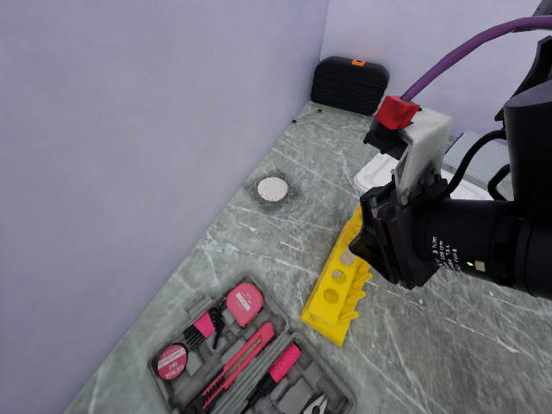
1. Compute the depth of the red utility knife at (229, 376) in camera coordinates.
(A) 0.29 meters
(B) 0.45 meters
A
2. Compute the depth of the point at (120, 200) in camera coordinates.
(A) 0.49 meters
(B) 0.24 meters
B
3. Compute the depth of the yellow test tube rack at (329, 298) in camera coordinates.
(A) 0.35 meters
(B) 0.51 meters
A
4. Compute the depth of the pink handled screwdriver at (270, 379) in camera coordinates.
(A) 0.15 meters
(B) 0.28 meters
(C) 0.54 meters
B
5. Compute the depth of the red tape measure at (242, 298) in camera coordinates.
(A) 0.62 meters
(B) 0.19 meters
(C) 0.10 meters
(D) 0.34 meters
D
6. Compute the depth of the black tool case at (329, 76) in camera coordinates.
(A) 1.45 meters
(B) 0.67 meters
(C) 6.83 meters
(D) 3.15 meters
B
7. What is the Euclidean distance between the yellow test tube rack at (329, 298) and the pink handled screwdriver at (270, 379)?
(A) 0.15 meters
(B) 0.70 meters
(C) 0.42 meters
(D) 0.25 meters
A
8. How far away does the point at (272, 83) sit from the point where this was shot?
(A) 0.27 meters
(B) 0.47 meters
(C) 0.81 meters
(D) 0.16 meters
B
